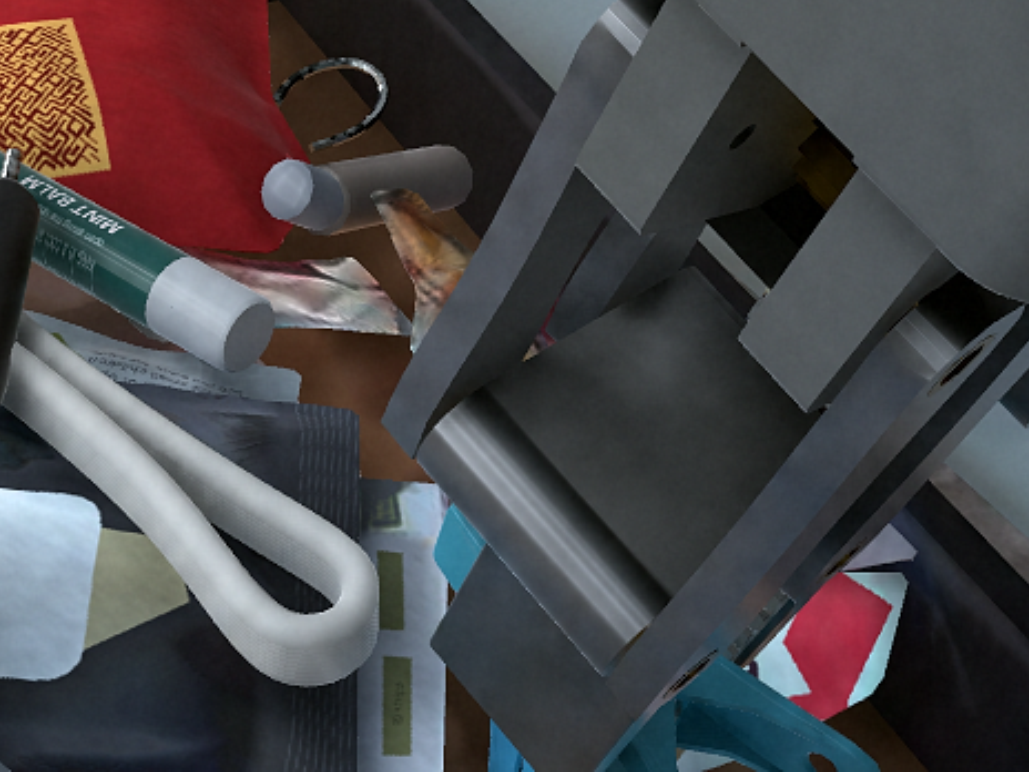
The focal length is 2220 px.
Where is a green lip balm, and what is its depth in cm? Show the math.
Position in the image: (125, 269)
Endpoints: (114, 308), (154, 235)
Apparent size = √((154 − 114)² + (308 − 235)²) = 83 px
Actual size ≈ 1.4 cm
Depth = focal length × actual size / apparent size = 2220 × 1.4 / 83 = 37.4 cm
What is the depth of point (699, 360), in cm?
19.1
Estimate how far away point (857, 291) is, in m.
0.140
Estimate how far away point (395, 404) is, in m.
0.184
